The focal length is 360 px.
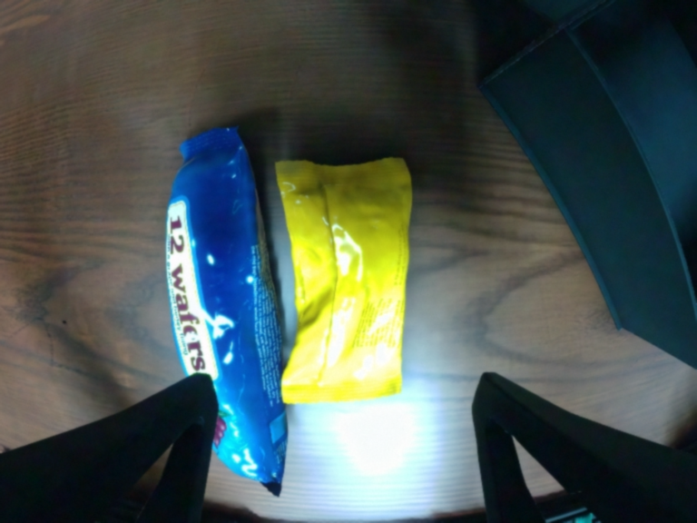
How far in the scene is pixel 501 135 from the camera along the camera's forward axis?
0.558 feet

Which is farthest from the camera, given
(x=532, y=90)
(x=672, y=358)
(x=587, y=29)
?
(x=672, y=358)

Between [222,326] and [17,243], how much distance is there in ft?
0.628

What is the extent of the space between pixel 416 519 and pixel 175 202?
0.263 meters

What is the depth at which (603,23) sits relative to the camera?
150mm

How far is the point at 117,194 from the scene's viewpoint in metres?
0.175

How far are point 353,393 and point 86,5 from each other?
30.3 cm

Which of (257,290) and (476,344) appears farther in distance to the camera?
(476,344)

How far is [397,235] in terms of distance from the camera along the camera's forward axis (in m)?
0.150

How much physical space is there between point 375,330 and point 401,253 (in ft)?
0.130

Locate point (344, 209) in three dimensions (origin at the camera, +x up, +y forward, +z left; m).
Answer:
(0.021, 0.142, 0.002)

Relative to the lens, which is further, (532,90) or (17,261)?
(17,261)

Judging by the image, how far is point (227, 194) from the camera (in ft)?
0.455

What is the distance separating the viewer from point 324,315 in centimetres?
15.7

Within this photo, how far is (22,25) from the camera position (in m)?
0.149

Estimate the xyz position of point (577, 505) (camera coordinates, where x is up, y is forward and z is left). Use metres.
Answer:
(-0.199, 0.200, -0.187)

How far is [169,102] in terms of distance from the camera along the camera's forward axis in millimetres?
166
